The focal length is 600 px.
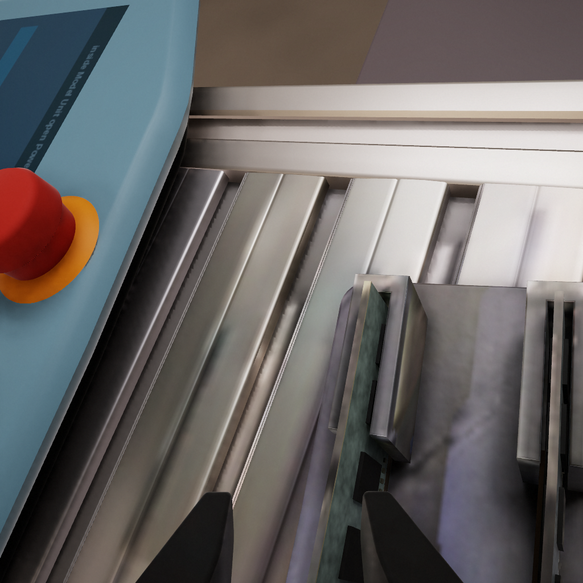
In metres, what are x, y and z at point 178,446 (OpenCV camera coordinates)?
(-0.031, 0.043, 0.167)

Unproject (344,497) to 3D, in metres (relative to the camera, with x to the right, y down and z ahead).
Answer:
(0.010, 0.038, 0.110)

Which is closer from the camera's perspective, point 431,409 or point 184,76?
point 431,409

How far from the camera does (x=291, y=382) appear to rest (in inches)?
6.40

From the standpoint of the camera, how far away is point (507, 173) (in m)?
0.17

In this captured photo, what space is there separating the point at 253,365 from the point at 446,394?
5.7cm

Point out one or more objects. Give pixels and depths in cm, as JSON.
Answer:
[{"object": "ram stick", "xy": [556, 413], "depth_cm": 9.8}]

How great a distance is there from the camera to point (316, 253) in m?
0.19

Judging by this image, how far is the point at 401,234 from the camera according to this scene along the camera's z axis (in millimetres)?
171

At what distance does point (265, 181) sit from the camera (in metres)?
0.20

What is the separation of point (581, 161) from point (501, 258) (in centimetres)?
3.5

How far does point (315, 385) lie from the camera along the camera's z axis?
159 mm

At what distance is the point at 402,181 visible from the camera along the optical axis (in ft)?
0.59

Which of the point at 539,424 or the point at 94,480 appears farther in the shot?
the point at 94,480

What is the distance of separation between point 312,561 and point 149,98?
0.15 metres

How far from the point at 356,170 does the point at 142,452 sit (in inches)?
4.16

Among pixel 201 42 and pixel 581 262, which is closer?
pixel 581 262

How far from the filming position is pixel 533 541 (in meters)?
0.12
